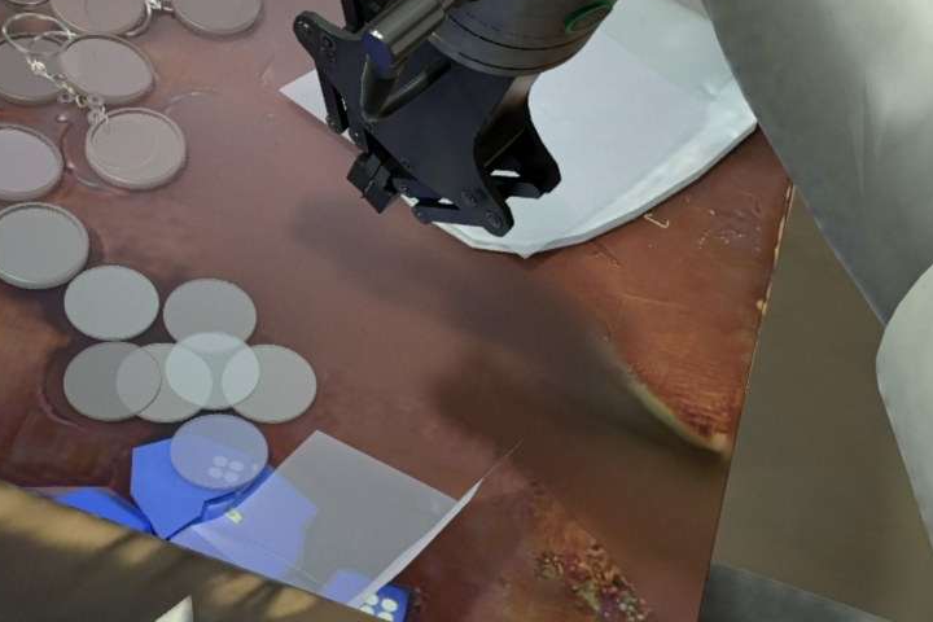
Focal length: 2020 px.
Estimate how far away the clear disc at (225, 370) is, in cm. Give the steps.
Physical size: about 3.7 cm
Edge pixels: (164, 370), (260, 370)
Size in the image = 260 - 164 = 96 px
Depth = focal length * physical size / size in the image = 2020 * 3.7 / 96 = 77.9 cm
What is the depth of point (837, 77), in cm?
34.1
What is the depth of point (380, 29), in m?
0.472
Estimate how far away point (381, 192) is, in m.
0.642
